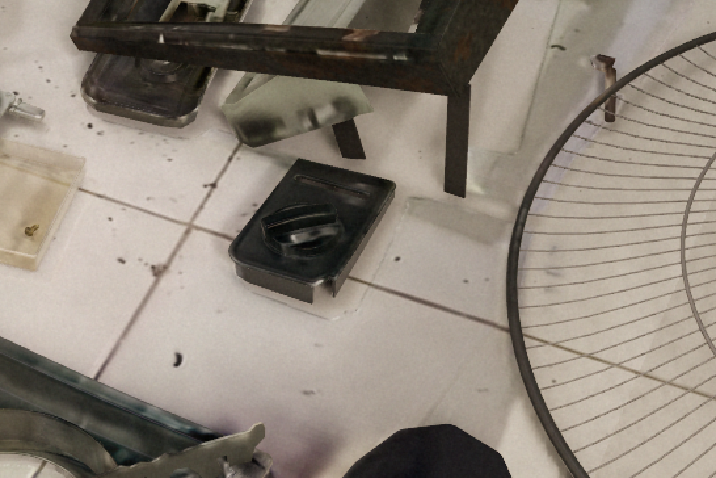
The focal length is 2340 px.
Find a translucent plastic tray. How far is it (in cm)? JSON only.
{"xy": [1, 181], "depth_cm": 144.9}
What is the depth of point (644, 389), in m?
1.328
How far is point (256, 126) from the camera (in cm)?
146.5
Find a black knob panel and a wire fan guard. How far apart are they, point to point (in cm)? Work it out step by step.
Black knob panel: pixel (303, 227), depth ≈ 138.9 cm
Wire fan guard: pixel (546, 423), depth ≈ 128.7 cm
Offset in the image plane ≈ 16.4 cm
Depth offset = 138.9 - 128.7 = 10.2 cm
Distance = √(offset in the image plane² + depth offset²) = √(16.4² + 10.2²) = 19.3 cm
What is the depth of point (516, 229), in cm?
139.4
